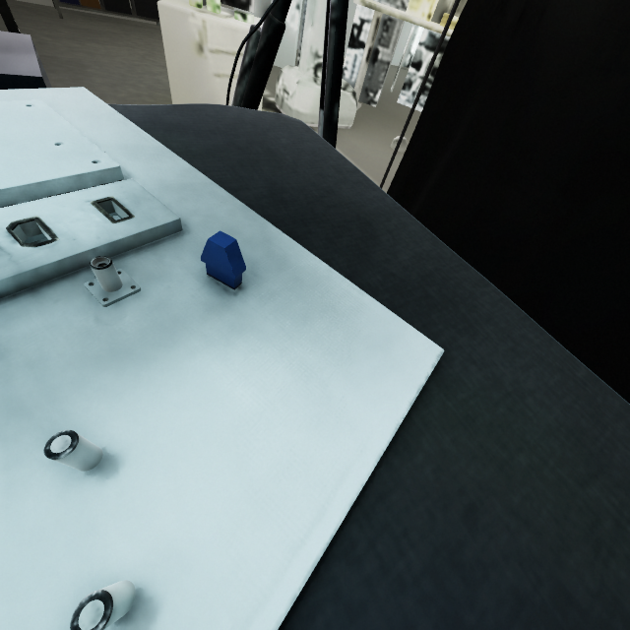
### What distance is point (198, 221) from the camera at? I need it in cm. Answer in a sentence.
Point (198, 221) appears at a camera distance of 17.6 cm.

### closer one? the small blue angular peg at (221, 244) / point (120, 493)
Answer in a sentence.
Between the small blue angular peg at (221, 244) and point (120, 493), the one closer to the camera is point (120, 493).

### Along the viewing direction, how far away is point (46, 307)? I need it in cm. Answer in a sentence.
The distance between the lens and point (46, 307) is 12.0 cm.

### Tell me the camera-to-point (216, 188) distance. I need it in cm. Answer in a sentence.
Along the camera's viewing axis, point (216, 188) is 20.3 cm out.

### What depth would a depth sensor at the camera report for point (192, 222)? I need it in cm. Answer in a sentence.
Point (192, 222) sits 17.4 cm from the camera.

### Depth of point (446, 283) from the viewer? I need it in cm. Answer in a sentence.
Point (446, 283) lies at roughly 20.1 cm from the camera.

